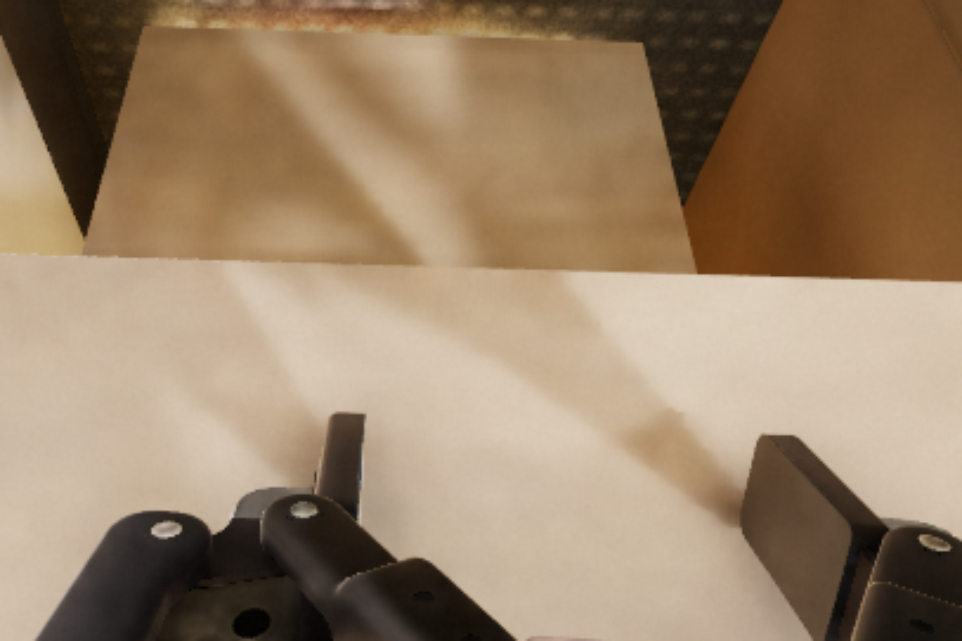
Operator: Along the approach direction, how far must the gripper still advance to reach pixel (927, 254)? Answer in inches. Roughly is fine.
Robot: 11 inches
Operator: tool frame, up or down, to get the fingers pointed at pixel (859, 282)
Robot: up
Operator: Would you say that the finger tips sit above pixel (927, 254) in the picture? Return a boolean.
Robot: false
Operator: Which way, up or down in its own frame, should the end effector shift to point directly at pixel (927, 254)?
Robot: down
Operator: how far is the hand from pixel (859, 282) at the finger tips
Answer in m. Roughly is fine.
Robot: 0.09 metres
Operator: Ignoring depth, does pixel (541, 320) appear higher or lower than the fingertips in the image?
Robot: higher
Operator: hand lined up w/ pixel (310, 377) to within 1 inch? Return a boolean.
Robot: false
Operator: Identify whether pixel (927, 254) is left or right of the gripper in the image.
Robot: right
